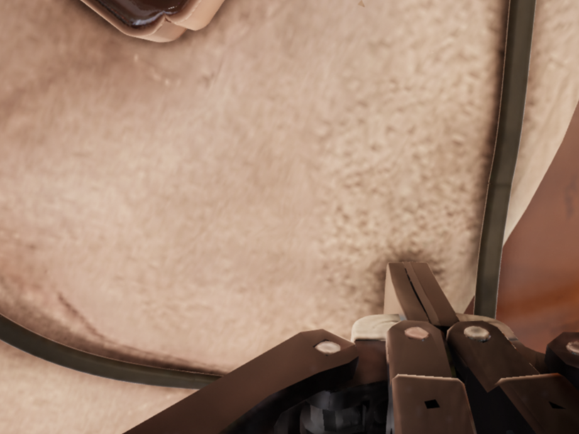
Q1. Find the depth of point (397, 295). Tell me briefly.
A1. Roughly 148 millimeters.

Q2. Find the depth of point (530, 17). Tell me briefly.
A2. Roughly 141 millimeters.

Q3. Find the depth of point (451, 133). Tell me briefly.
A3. Roughly 157 millimeters.

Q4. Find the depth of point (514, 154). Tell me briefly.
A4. Roughly 153 millimeters.

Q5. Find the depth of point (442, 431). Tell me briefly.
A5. Roughly 88 millimeters.

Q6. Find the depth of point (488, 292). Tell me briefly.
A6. Roughly 163 millimeters.

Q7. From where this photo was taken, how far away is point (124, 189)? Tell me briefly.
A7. 156 millimeters.

